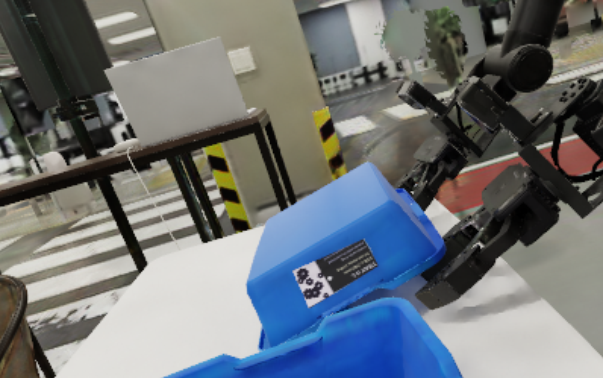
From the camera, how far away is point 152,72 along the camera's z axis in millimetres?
1616

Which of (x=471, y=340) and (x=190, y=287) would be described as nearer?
(x=471, y=340)

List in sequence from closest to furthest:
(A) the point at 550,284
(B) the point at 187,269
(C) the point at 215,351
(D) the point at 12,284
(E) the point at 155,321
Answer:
(C) the point at 215,351, (E) the point at 155,321, (B) the point at 187,269, (D) the point at 12,284, (A) the point at 550,284

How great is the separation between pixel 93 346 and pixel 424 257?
513 millimetres

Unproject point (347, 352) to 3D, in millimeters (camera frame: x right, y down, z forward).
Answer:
(40, 142, 439)

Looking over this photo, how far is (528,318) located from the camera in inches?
18.96

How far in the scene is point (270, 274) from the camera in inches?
22.29

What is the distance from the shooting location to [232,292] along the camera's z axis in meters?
0.81

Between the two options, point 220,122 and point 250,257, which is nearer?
point 250,257

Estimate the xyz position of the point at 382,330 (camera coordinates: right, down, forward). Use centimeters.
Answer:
(7.0, 12.2, 43.9)

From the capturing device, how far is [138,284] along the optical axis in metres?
1.00

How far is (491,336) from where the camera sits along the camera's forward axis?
474mm

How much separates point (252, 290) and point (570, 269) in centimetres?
184.6

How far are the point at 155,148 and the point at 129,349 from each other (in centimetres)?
101.4

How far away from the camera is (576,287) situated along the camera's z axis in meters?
1.85

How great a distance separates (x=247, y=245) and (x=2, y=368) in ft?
3.17

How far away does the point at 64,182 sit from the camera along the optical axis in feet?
5.56
